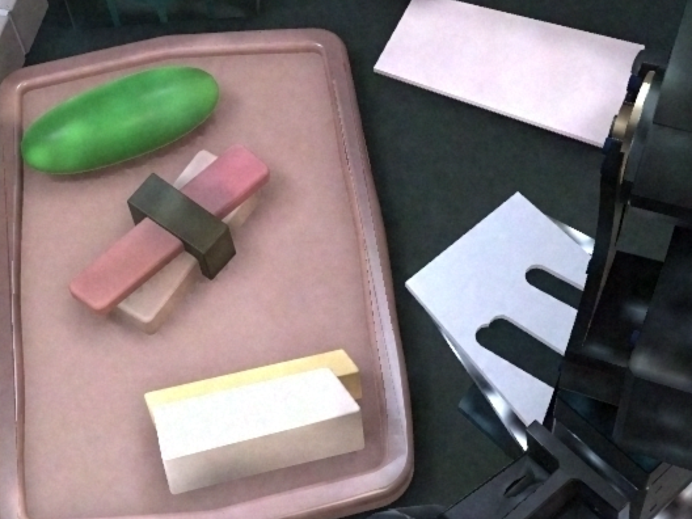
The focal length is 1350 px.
please estimate depth for the white flat utensil located at (488, 68)
Give it in centimetres. Leave out the unit.
Answer: 57.7
Can you tell how much farther the camera is from the surface at (372, 497) than from the surface at (594, 511) (centimetres)? Leave out the unit.
Answer: 15.3
Camera distance of the green cucumber located at (165, 113) (centimetres)? Leave out the unit.
Answer: 54.1
Tell me how far into the scene the surface at (67, 265) sits, measured from the camera. Give it in centimetres. Leave out the unit.
Answer: 53.2
How far away from the viewer does the surface at (393, 401) sit (centimetres)? Leave out the unit.
Answer: 49.1
From this vantage point, how far off is the surface at (287, 506) (centimetres)? Leave out the unit.
Answer: 47.1
